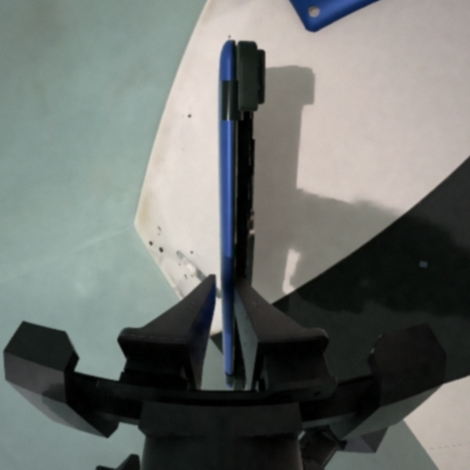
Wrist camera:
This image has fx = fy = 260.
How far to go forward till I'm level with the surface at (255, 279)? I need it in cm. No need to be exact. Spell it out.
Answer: twelve centimetres
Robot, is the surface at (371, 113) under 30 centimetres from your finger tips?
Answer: yep
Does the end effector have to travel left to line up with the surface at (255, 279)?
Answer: nope
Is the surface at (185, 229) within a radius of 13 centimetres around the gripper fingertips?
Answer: nope
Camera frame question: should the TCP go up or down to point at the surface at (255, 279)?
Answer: down
